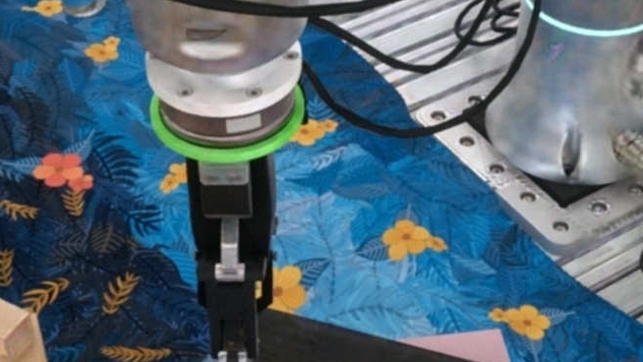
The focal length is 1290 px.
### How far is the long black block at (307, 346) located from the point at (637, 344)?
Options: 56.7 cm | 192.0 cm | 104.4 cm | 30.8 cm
30.8 cm

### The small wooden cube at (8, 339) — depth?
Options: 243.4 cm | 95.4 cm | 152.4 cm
95.4 cm

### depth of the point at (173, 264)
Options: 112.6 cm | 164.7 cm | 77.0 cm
112.6 cm

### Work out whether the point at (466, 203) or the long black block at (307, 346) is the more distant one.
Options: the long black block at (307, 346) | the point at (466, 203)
the point at (466, 203)

